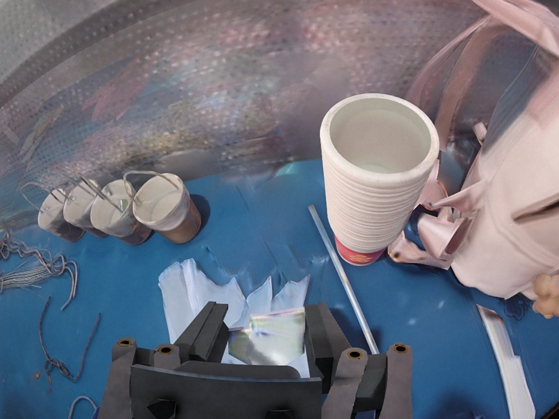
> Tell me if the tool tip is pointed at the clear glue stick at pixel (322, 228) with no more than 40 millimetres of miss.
No.
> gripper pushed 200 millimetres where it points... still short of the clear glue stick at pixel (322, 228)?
No.
